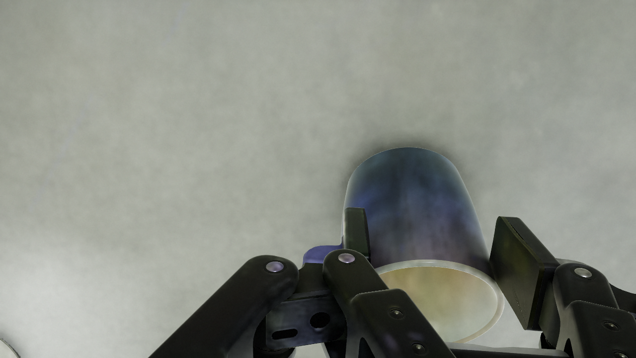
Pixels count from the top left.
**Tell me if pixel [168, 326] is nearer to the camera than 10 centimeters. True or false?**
False

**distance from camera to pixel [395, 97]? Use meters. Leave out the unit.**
0.216

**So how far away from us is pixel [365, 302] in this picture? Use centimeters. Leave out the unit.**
9.3

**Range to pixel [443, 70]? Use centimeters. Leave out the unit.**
21.1

